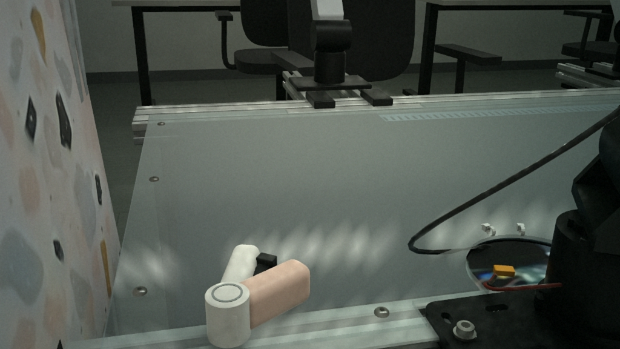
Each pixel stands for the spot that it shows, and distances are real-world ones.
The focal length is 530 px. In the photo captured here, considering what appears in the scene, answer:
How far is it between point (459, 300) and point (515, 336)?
0.042m

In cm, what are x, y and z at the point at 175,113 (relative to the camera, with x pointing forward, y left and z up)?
(74.8, 19.1, 8.7)

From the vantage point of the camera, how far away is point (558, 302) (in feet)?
1.017

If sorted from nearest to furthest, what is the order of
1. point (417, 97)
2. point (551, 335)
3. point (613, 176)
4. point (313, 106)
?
point (613, 176) → point (551, 335) → point (313, 106) → point (417, 97)

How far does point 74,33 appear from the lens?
0.431 m

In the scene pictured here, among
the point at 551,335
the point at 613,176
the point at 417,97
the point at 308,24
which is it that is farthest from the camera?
the point at 308,24

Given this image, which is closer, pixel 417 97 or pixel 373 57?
pixel 417 97

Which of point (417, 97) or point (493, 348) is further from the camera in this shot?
point (417, 97)

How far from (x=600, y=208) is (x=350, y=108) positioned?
1.664ft

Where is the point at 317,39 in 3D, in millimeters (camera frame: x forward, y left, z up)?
(859, -12, 221)

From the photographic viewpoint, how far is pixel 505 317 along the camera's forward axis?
32.3 cm

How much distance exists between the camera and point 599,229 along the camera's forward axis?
0.887 feet

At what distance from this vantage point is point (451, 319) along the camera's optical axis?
32.3cm

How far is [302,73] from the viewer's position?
4.549ft

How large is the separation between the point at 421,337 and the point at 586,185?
0.142m

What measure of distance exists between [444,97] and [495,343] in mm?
602

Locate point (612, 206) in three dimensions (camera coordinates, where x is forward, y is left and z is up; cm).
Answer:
(30.3, -17.4, -1.8)

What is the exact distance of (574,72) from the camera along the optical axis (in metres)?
1.099

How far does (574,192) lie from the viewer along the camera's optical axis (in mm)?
332

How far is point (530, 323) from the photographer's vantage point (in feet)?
1.043

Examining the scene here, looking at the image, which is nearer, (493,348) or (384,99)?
(493,348)

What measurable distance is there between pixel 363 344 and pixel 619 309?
14.1 centimetres

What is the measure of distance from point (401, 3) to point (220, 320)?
66.84 inches
